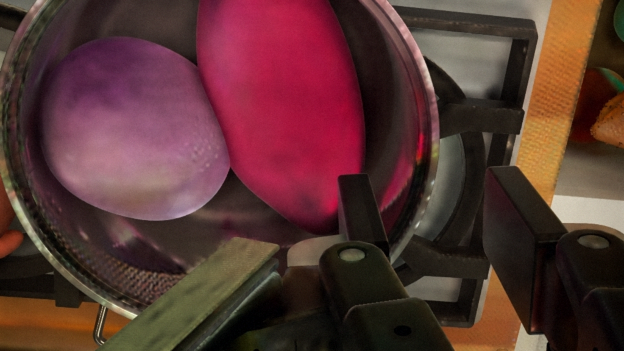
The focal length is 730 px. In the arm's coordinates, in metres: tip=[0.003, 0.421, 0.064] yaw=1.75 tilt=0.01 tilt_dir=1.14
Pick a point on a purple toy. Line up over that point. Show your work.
Purple toy: pixel (158, 164)
Going straight down, the gripper lands at: (374, 86)
Error right in the picture ≈ -0.072 m
Error up in the picture ≈ -0.006 m
Picture right, in the arm's axes = (cos(yaw), sin(yaw)) = (cos(1.75), sin(1.75)) = (-0.178, 0.984)
Picture up, in the arm's axes = (-sin(yaw), cos(yaw)) = (-0.984, -0.178)
Move = error right × picture right + error up × picture up = -0.072 × (-0.178, 0.984) + (-0.006) × (-0.984, -0.178) = (0.019, -0.070) m
Goal = tip + move = (0.003, 0.421) + (0.019, -0.070) = (0.022, 0.351) m
Distance to move = √(0.019² + (-0.070)²) = 0.073 m
Lined up already (within 0.02 m)? 0.073 ≥ 0.02, so no
